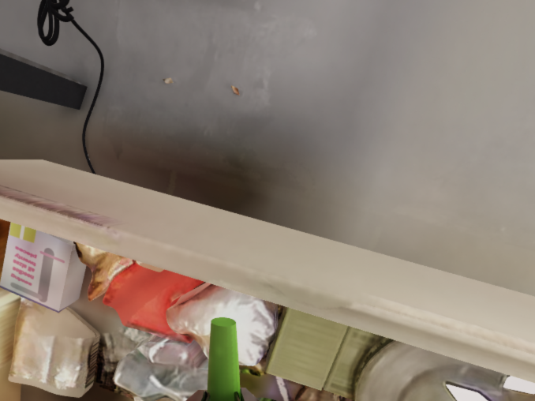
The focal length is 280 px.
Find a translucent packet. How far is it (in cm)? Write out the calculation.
Position in the image: (64, 342)
Opposite edges: (14, 340), (97, 357)
Size in pixels = sqrt((97 - 14)**2 + (357 - 340)**2) = 85 px
Physical size ~ 9.2 cm
Distance from the camera = focal length * physical size / size in pixels = 280 * 9.2 / 85 = 30.3 cm
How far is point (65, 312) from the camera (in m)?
0.314
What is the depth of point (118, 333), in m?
0.319
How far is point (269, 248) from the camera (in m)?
0.224
